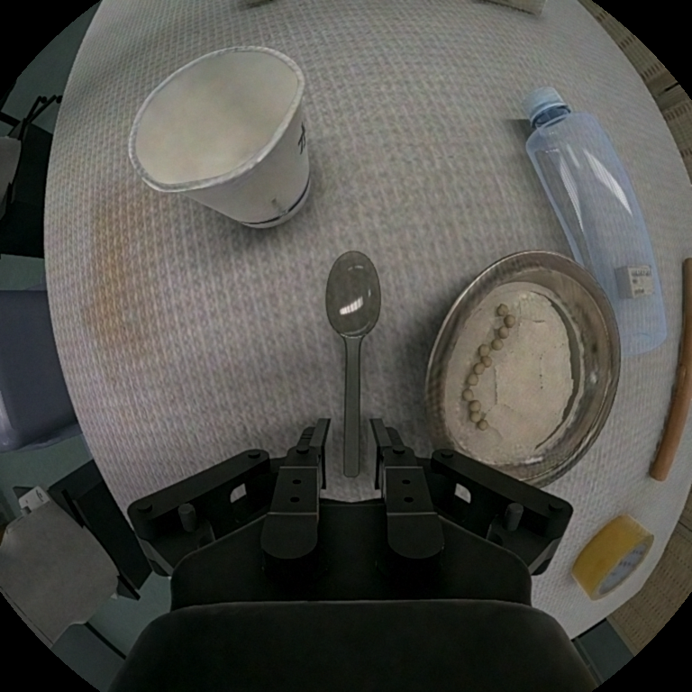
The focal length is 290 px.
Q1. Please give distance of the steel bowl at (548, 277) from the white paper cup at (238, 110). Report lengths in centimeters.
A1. ~18.6 centimetres

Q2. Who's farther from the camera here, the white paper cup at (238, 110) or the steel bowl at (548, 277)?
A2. The steel bowl

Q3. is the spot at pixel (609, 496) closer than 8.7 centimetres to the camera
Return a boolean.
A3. False

